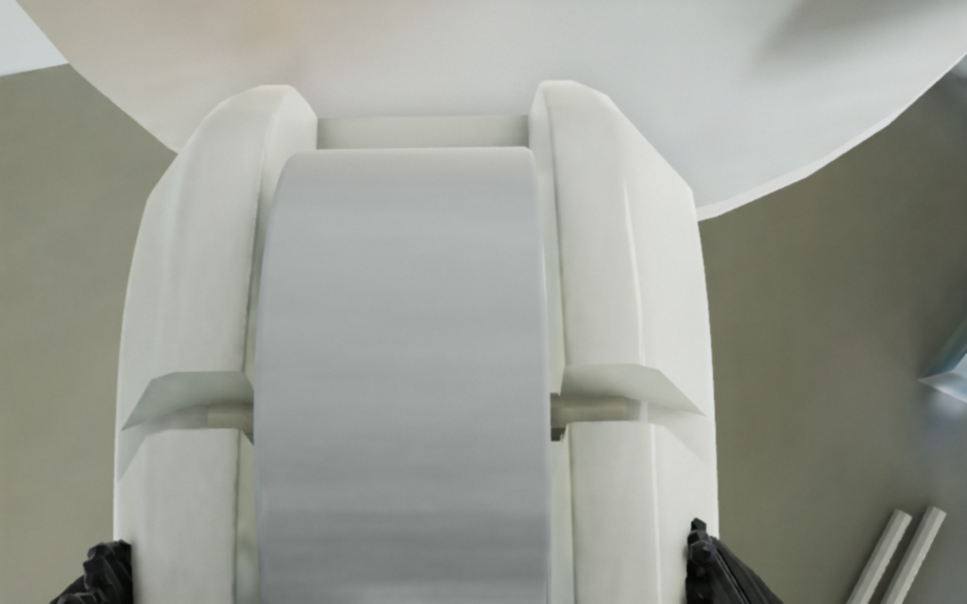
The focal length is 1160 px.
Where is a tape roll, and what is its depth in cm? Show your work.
Location: (448, 299)
Opposite edges: (254, 375), (549, 375)
Size in the image = 549 - 254 = 295 px
Physical size ≈ 1.8 cm
Depth = focal length * physical size / size in the image = 1160 * 1.8 / 295 = 7.1 cm
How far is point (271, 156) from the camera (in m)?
0.096
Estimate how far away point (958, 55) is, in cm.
14.8
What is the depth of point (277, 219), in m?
0.076
